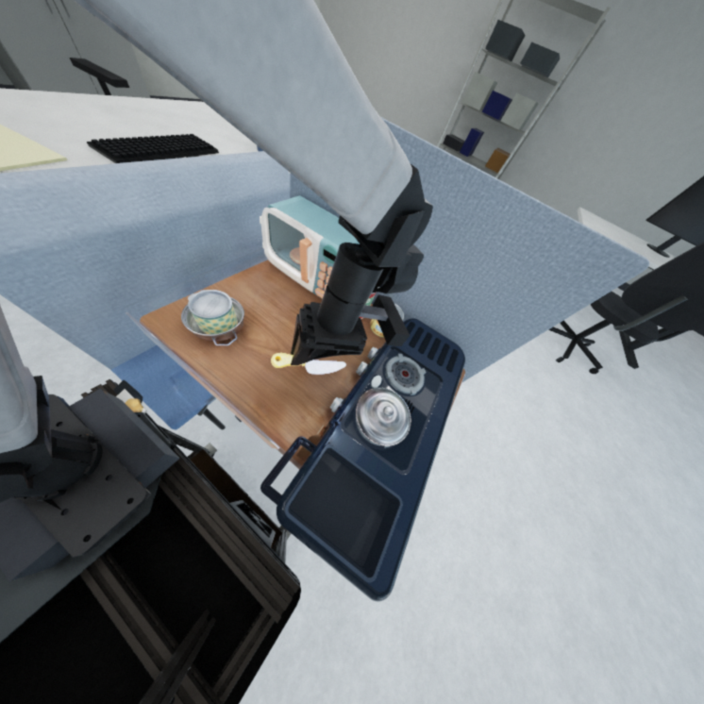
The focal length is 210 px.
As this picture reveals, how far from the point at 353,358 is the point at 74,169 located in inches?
24.34

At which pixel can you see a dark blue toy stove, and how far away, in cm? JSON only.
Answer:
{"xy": [351, 496], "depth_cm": 30.2}

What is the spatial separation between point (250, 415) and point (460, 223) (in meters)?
0.476

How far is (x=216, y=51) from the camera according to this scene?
8.1cm

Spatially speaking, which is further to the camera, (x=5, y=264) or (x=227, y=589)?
(x=5, y=264)

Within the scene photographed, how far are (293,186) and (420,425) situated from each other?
58.3 cm

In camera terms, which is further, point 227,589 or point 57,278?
point 57,278

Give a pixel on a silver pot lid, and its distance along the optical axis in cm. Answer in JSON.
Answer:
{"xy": [387, 419], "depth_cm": 32.4}

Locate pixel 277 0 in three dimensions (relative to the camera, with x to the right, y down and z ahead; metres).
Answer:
(-0.026, -0.126, 0.080)

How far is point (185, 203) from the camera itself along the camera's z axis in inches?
19.90

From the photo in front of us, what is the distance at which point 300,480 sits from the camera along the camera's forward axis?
272mm

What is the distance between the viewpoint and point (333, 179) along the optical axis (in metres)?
0.137

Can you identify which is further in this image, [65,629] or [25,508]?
[65,629]

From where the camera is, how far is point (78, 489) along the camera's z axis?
238mm

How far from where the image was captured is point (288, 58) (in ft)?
0.299

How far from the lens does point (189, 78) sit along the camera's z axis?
83 millimetres

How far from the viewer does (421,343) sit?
1.531 feet

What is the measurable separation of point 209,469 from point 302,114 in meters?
0.965

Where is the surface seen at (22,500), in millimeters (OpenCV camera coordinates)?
(-345, 159, 218)
